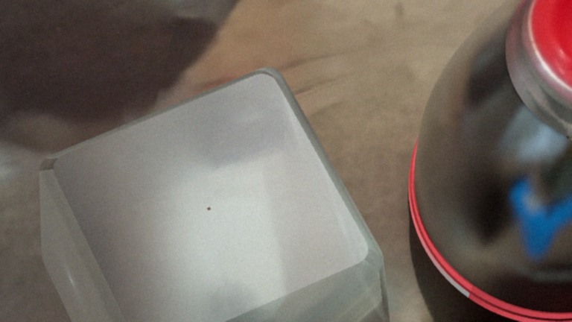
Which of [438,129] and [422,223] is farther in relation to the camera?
[422,223]

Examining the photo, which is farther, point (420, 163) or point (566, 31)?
point (420, 163)

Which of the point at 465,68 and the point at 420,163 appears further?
the point at 420,163

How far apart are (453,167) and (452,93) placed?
0.04m

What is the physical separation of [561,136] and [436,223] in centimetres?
14.7

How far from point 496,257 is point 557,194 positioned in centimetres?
8.0

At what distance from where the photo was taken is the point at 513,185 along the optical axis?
1072mm

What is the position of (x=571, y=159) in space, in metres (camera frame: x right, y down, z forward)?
(0.137, -0.001, 1.040)

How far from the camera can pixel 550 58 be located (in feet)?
3.36

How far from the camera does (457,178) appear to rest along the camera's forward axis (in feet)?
3.64

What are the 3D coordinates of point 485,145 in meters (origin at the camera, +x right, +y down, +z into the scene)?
(0.099, -0.008, 1.074)

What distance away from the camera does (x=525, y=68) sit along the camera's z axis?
1028 millimetres

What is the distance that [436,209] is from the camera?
1151 millimetres

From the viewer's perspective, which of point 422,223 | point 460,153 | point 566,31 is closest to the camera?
point 566,31

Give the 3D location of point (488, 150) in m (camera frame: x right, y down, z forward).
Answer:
(0.100, -0.005, 1.073)

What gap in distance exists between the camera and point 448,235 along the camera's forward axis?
1155 millimetres

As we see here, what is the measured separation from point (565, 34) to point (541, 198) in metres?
0.09

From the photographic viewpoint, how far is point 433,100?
1.14 m

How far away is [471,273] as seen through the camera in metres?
1.17

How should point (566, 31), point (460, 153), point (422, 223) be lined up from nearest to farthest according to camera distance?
point (566, 31) < point (460, 153) < point (422, 223)

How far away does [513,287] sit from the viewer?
115.3 cm

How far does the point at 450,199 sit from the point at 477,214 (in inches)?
0.85
